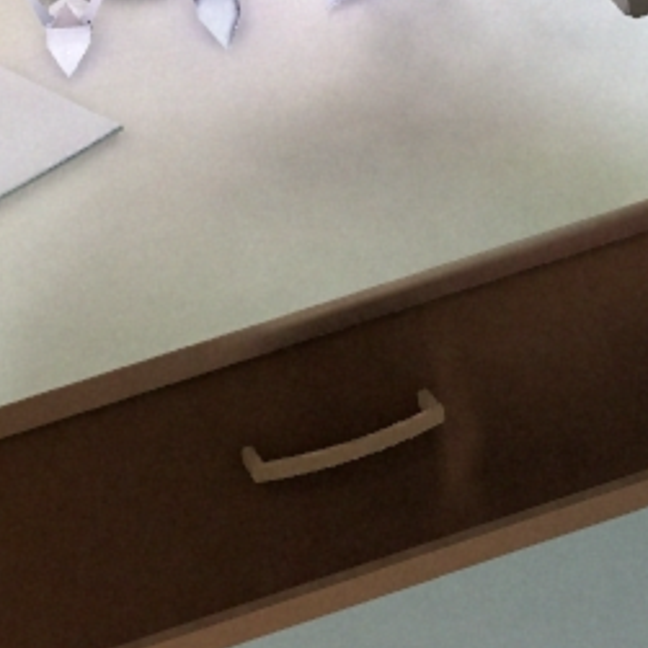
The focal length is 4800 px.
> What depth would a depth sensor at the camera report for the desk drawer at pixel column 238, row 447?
2.25 meters
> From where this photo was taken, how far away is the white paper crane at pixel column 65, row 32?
2.44 meters
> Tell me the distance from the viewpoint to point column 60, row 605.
2.26 meters
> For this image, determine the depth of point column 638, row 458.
2.34 meters
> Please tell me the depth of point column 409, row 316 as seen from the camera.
2.25 meters
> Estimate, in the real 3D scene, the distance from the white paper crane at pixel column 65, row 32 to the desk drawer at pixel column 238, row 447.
0.29 meters
